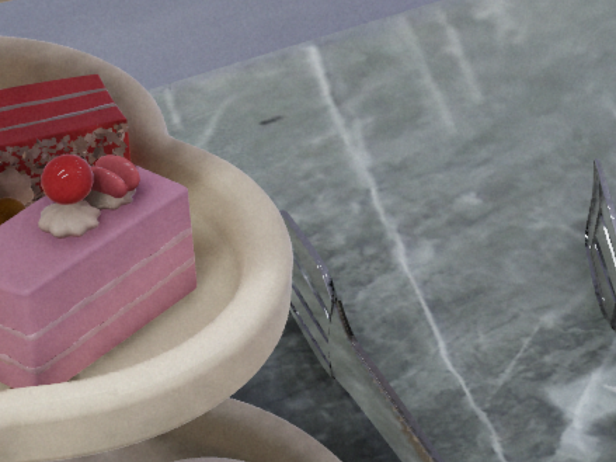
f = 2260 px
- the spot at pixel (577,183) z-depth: 888 millimetres.
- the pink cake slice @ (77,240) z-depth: 581 millimetres.
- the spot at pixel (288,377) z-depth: 798 millimetres.
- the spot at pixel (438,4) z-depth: 1000 millimetres.
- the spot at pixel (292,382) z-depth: 796 millimetres.
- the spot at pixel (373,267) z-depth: 848 millimetres.
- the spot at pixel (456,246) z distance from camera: 857 millimetres.
